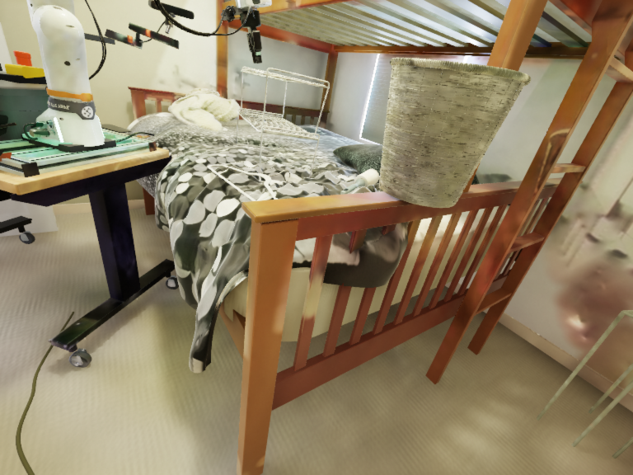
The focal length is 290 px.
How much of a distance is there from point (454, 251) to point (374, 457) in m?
0.779

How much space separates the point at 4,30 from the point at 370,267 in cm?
240.0

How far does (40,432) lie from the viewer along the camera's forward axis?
3.079ft

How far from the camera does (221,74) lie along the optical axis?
84.51 inches

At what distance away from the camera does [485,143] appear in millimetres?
580

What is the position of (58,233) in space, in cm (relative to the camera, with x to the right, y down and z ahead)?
(-170.0, -2.4, 191.2)

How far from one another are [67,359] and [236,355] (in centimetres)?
66.1

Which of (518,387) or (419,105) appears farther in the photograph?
(518,387)

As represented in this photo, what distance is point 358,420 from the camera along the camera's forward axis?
1134mm

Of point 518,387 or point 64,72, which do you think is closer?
point 64,72

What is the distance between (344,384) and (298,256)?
859 millimetres

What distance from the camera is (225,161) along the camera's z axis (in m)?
1.211

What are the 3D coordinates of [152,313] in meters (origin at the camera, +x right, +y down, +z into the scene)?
(-0.813, 0.379, 1.444)

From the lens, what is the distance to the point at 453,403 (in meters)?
1.266

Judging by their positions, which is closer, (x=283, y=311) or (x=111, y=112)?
(x=283, y=311)

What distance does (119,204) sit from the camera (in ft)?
3.728

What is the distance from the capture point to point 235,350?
4.371 ft
